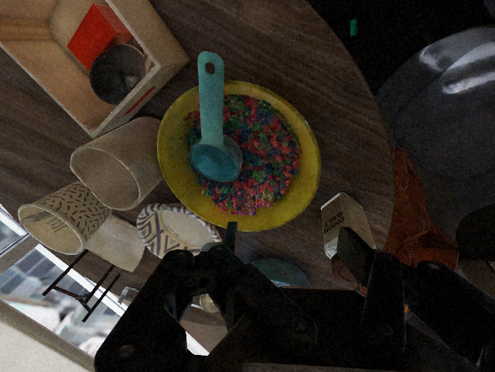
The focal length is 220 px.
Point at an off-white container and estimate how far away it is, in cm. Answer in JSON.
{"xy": [114, 173], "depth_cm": 28.6}
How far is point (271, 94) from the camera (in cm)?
18.7
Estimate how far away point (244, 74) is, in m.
0.244
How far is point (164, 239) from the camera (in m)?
0.409
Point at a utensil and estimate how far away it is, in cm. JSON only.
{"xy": [210, 91], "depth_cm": 18.9}
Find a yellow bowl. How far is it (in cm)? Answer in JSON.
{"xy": [175, 150], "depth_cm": 26.1}
